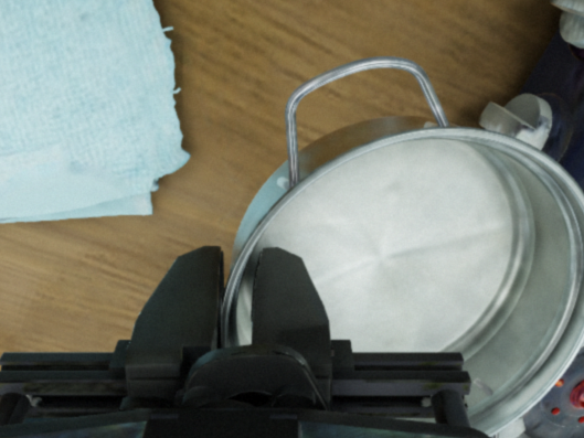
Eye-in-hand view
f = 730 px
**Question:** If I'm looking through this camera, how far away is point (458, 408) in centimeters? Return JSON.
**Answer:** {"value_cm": 14.7}

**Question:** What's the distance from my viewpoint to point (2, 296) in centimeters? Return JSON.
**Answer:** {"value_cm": 28.0}

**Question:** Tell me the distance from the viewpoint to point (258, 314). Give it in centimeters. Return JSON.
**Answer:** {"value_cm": 16.2}

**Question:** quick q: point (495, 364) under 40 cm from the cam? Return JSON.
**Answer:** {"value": true}

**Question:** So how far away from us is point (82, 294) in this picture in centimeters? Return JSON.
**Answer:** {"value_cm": 28.6}

